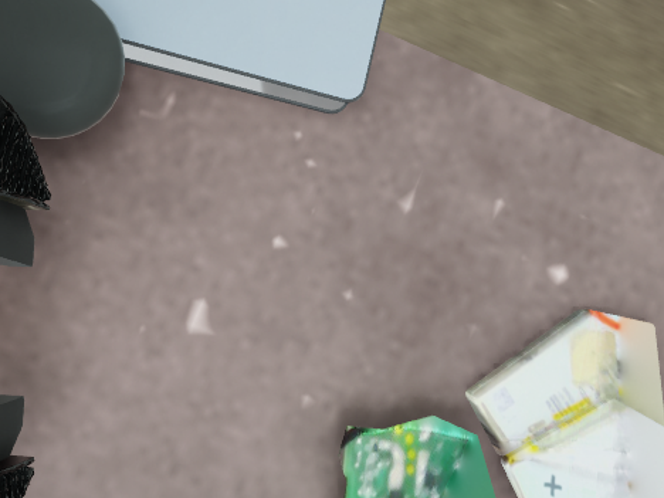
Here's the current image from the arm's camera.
The surface at (x=549, y=390) vs the surface at (x=50, y=43): how much deeper into the scene is the first?

4.0 cm

What is the distance between the camera and the flat panel seen at (x=139, y=60)?

22.0 cm

I'm wondering how far the surface at (x=352, y=68) is from the flat panel seen at (x=139, y=60).

7.8 cm

Check whether the surface at (x=626, y=439) lies at a greater depth than the surface at (x=4, y=420). True or false?

true

Is the surface at (x=24, y=222) located more distant from the camera compared to the surface at (x=593, y=390)? True or false?

false

Depth to the surface at (x=352, y=68), please.

23.5 cm

The surface at (x=24, y=222) is how far from the surface at (x=549, y=390)?

18.8 cm

